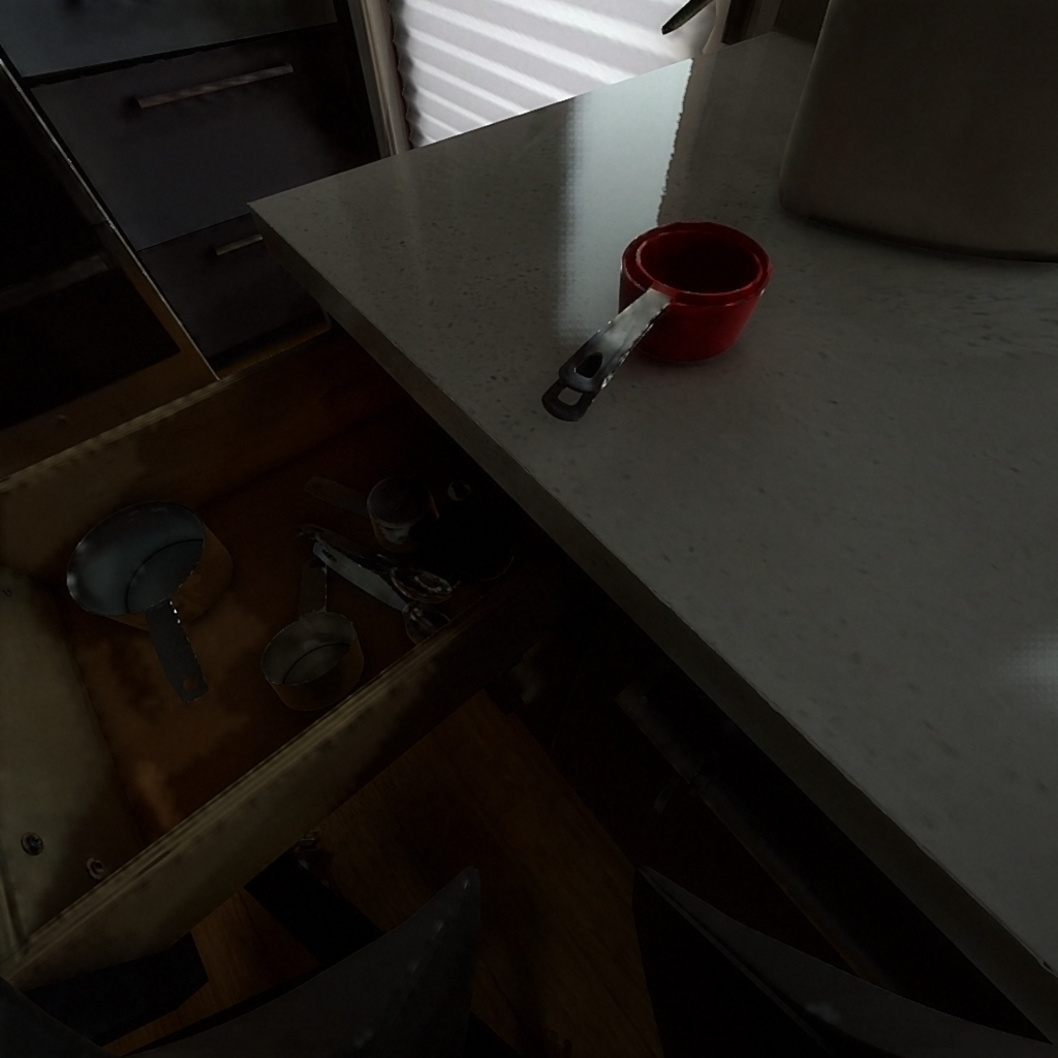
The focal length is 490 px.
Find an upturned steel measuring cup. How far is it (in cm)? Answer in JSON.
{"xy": [405, 505], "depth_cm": 35.8}
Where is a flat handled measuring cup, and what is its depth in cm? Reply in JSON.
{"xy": [306, 676], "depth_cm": 32.0}
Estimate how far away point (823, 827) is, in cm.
22.2
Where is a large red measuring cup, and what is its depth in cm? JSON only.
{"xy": [697, 323], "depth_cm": 23.5}
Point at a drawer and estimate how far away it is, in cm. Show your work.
Pixel: (177, 178)
Endpoints: (81, 168), (356, 106)
Span in pixels = √((356 - 81)² + (168 - 106)²) = 282 px
Physical span ≈ 64.7 cm
Distance = focal length · physical span / span in pixels = 490 · 64.7 / 282 = 112.4 cm
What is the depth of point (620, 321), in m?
0.22
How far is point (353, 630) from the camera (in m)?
0.32
